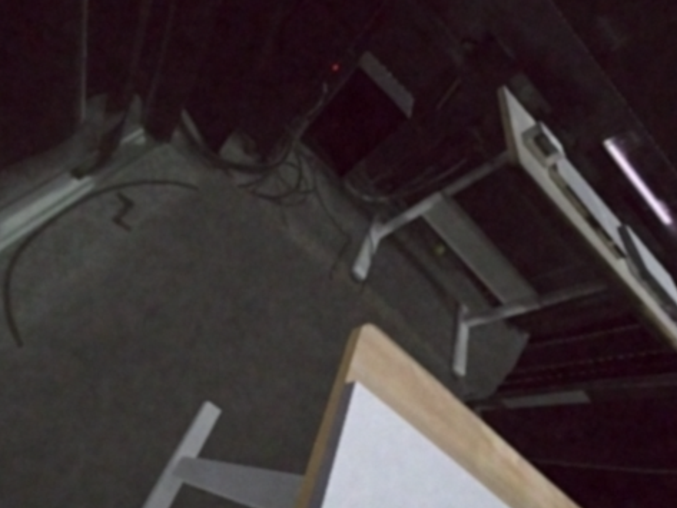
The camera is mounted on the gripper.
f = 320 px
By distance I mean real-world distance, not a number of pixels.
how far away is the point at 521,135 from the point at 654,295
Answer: About 0.71 metres.
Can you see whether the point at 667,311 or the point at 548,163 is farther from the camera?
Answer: The point at 667,311.
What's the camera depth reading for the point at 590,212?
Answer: About 1.21 metres.
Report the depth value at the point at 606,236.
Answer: About 1.24 metres.
